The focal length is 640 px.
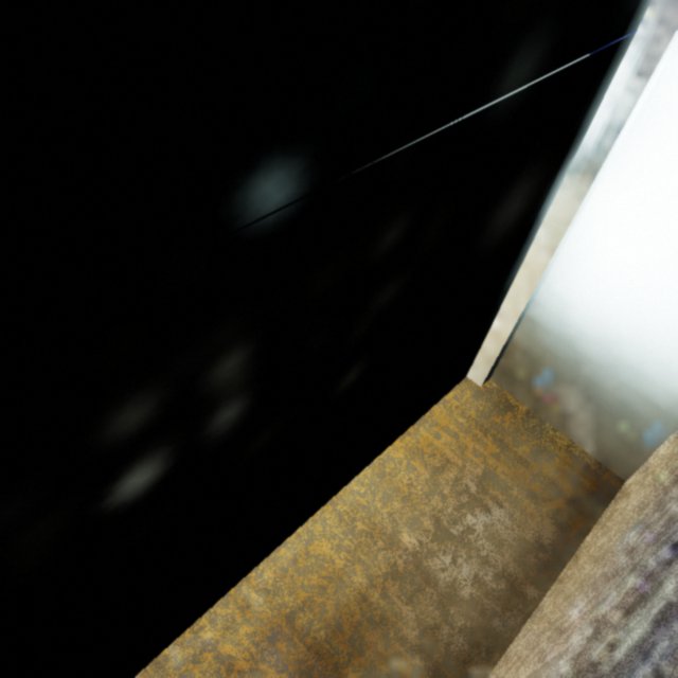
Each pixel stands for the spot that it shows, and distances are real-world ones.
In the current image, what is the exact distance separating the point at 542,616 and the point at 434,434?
830 millimetres

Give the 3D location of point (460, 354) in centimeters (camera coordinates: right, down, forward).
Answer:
(46.0, 5.8, 244.4)

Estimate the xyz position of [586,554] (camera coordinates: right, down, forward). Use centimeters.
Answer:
(77.4, 67.5, 201.6)

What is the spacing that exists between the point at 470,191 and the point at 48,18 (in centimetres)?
111.1

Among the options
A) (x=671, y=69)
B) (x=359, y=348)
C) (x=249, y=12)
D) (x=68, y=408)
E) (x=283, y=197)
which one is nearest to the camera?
(x=249, y=12)

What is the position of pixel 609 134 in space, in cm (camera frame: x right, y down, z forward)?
(78.6, -59.5, 187.1)

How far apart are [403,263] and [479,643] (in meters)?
1.32

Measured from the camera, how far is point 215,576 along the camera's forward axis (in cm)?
184.0

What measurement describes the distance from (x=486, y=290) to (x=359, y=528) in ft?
3.05

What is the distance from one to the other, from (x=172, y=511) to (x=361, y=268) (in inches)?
25.10

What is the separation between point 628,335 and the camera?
2.23 meters

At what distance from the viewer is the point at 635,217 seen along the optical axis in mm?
2011

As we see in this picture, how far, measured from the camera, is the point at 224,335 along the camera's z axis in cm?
106.6

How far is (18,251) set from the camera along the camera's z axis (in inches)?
26.02

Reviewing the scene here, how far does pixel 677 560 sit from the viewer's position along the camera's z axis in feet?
3.27

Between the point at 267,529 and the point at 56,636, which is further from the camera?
the point at 267,529

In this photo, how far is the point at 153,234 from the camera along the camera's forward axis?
2.605 feet

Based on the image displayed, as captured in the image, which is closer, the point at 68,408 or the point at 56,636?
the point at 68,408

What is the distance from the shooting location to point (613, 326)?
7.389 ft

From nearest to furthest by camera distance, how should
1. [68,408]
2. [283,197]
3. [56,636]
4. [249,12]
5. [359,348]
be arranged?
[249,12], [68,408], [283,197], [56,636], [359,348]

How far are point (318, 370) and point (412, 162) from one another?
51.8cm

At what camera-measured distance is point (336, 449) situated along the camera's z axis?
197.3cm

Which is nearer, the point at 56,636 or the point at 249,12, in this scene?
the point at 249,12
